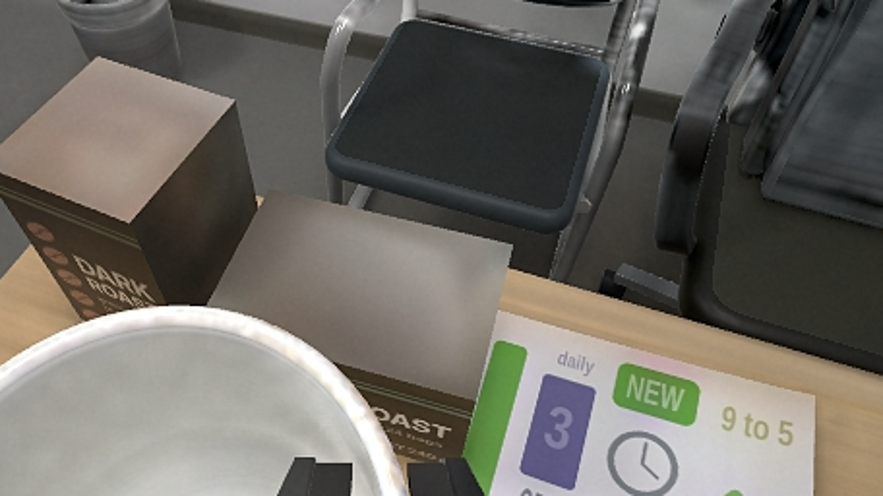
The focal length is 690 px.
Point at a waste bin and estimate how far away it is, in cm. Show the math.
Pixel: (122, 12)
Opposite edges: (69, 23), (170, 5)
Size in the image = √((170 − 69)² + (23 − 5)²) = 103 px
Physical size ≈ 23.4 cm
Distance = focal length × physical size / size in the image = 690 × 23.4 / 103 = 156.8 cm
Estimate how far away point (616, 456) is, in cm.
41.4
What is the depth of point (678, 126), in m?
0.837
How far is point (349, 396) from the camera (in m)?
0.126
